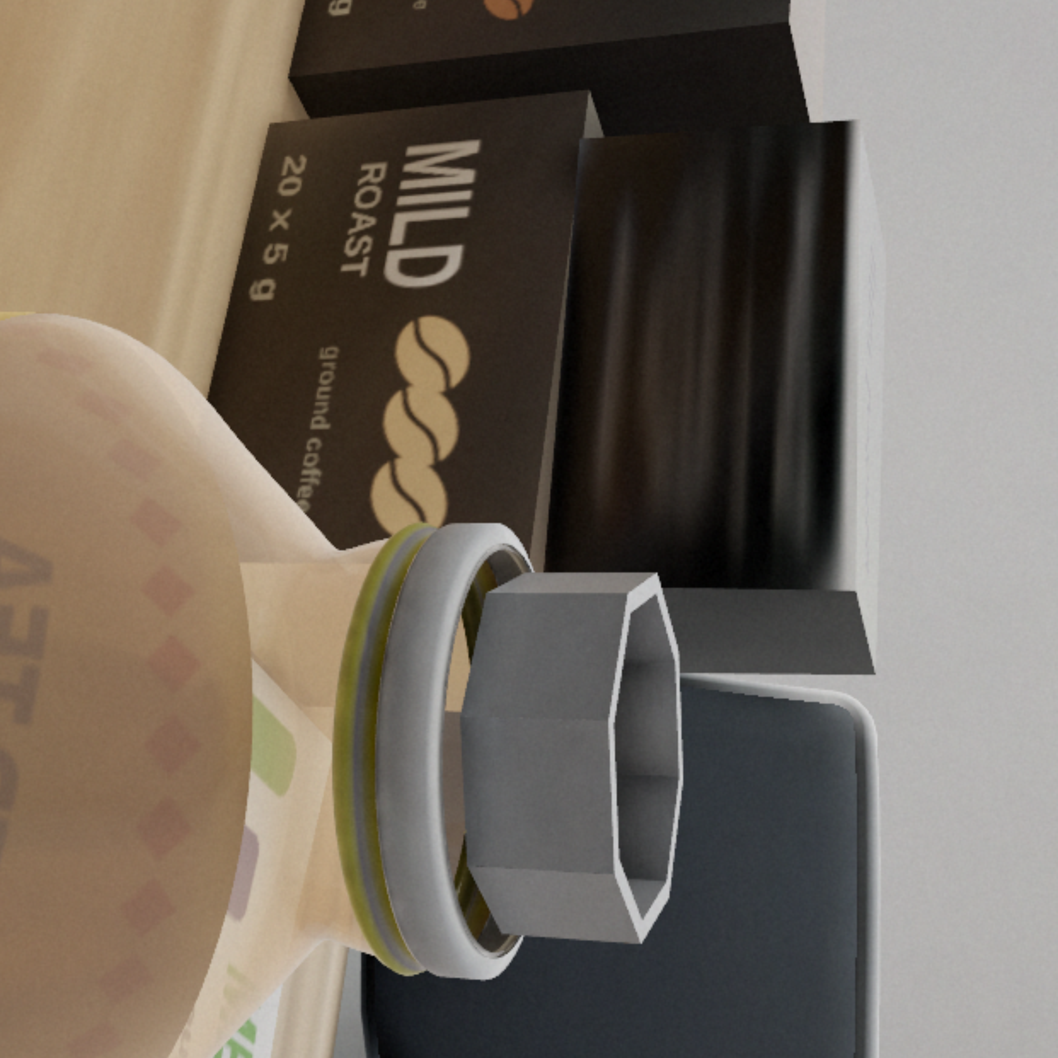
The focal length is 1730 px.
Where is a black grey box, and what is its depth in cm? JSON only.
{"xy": [701, 483], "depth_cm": 42.8}
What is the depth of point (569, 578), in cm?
12.2
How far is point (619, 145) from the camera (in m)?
0.472
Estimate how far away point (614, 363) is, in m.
0.448
